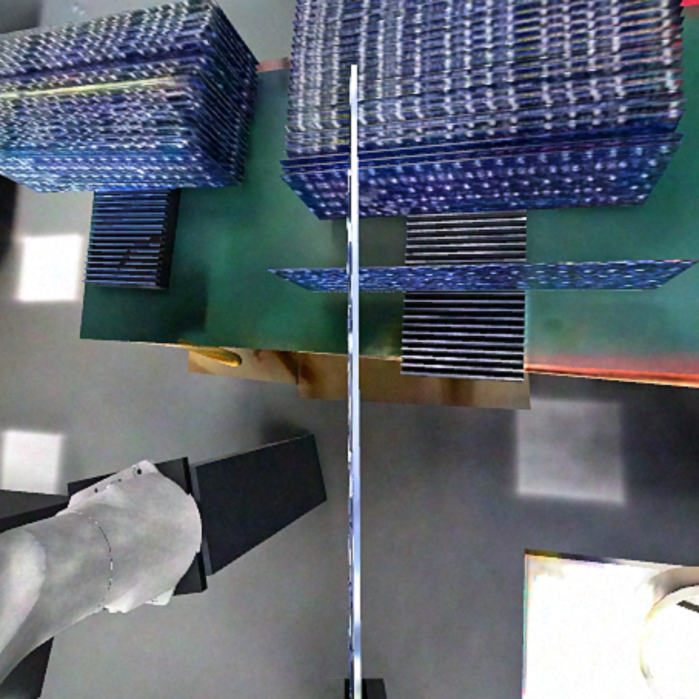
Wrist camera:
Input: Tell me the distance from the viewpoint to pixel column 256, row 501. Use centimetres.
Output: Roughly 81.3 cm from the viewpoint.
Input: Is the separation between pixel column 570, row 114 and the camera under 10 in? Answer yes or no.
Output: No
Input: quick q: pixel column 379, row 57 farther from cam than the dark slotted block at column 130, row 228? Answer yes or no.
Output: No
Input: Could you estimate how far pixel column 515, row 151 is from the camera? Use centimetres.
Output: Roughly 44.2 cm.
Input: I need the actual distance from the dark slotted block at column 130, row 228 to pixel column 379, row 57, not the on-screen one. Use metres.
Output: approx 0.437 m
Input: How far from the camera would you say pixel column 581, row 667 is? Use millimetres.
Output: That's 318 mm.
